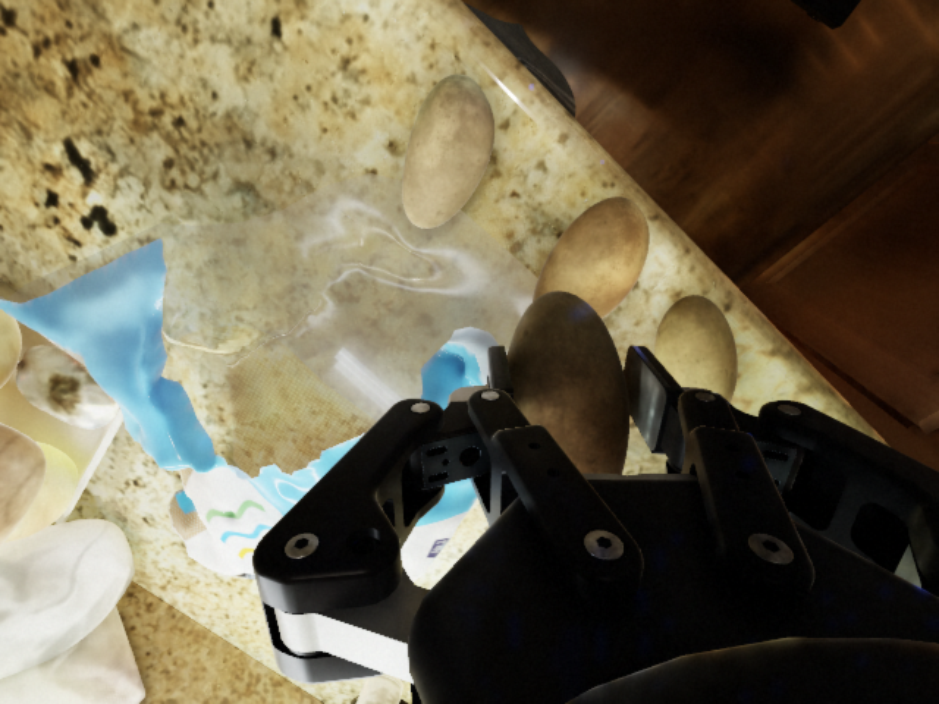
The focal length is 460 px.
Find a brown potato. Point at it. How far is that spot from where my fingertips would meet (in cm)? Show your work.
Where the fingertips would meet: at (563, 367), depth ≈ 16.9 cm
Brown potato: at (603, 267), depth ≈ 25.2 cm
Ahead = object depth - fingertip depth = 25.2 - 16.9 = 8.3 cm
Right of the fingertips ≈ 3.9 cm
Down from the fingertips ≈ -5.2 cm
Total distance = √(ahead² + right² + down²) = √(8.3² + 3.9² + (-5.2)²) = 10.5 cm
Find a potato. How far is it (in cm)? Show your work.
Location: (435, 163)
Edge pixels: (409, 142), (487, 164)
Size in pixels = √((487 - 409)² + (164 - 142)²) = 81 px
Actual size ≈ 4.4 cm
Distance = focal length · actual size / size in pixels = 460 · 4.4 / 81 = 25.0 cm
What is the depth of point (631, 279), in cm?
25.9
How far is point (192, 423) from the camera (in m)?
0.273
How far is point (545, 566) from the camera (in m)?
0.074
